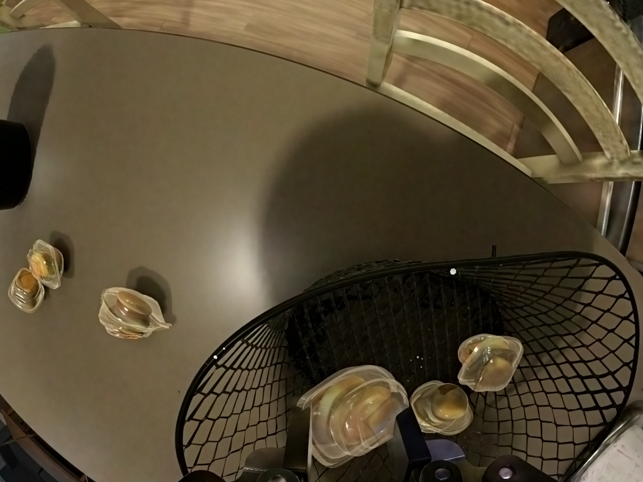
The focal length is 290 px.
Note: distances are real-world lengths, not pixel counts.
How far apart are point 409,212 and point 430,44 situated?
0.289 meters

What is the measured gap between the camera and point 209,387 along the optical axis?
7.57 inches

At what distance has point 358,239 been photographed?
0.552ft

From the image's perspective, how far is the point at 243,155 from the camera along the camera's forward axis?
0.162m

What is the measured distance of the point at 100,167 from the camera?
0.166m

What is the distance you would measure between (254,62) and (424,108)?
36.0 cm

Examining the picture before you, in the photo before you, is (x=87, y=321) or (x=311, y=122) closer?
(x=311, y=122)

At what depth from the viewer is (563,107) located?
0.669m

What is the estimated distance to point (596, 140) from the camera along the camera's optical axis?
0.503 m

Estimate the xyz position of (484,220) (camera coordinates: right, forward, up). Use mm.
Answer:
(104, 163, 13)

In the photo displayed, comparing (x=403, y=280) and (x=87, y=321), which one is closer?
(x=403, y=280)

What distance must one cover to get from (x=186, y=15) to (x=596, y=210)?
1.705 meters

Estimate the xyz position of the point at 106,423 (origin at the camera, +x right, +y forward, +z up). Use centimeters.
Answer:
(-24.3, 21.4, -20.7)

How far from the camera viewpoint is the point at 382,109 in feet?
0.507

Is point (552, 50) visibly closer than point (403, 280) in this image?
No

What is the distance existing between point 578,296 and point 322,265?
216 mm

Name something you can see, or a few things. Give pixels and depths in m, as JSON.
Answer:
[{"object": "black wire basket", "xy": [272, 315], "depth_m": 0.065}, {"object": "small packet", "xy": [125, 319], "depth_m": 0.148}]

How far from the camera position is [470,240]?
166 millimetres
